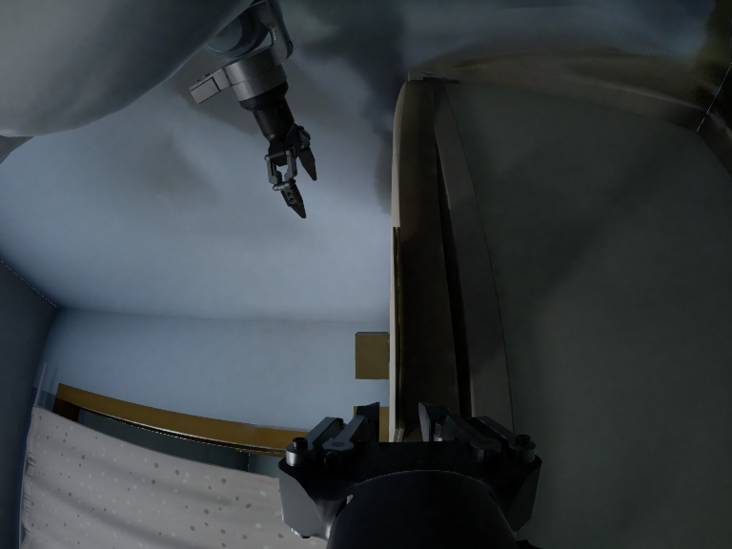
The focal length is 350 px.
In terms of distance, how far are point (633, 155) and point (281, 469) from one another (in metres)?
0.640

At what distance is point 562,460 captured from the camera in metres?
0.228

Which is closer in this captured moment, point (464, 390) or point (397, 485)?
point (397, 485)

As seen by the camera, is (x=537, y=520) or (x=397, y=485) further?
(x=537, y=520)

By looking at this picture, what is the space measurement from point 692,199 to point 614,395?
413 millimetres

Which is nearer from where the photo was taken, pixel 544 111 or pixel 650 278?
pixel 650 278

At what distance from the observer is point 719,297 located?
0.950ft

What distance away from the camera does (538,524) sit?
0.202 m

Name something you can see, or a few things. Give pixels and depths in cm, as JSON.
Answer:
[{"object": "flat cardboard blank", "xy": [396, 299], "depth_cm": 25.8}]

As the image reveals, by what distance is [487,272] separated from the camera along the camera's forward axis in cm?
31.8

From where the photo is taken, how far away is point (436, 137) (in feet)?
1.429

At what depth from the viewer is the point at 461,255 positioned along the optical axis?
32.9 centimetres

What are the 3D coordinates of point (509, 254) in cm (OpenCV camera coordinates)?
(15.0, -2.1, 34.0)

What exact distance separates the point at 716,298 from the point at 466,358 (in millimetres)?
381

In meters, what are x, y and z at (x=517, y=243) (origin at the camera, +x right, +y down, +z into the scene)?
(0.162, -0.033, 0.347)

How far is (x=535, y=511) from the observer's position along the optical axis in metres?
0.209

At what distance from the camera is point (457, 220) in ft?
1.159

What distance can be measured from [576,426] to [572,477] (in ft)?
0.151
